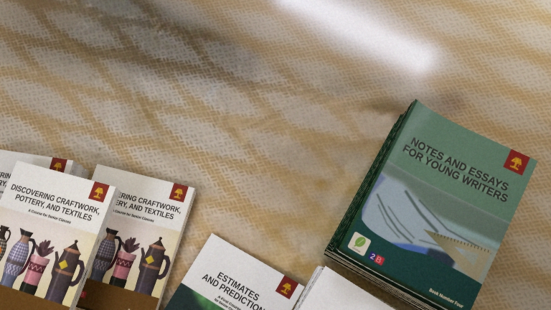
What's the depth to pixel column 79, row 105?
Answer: Around 1.34 meters.
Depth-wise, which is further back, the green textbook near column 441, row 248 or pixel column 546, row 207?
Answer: Pixel column 546, row 207.
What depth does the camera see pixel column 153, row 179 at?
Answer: Around 1.24 meters.
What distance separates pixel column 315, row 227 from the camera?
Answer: Around 1.21 meters.
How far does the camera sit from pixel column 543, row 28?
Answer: Around 1.28 meters.
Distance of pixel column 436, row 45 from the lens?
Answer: Around 1.29 meters.
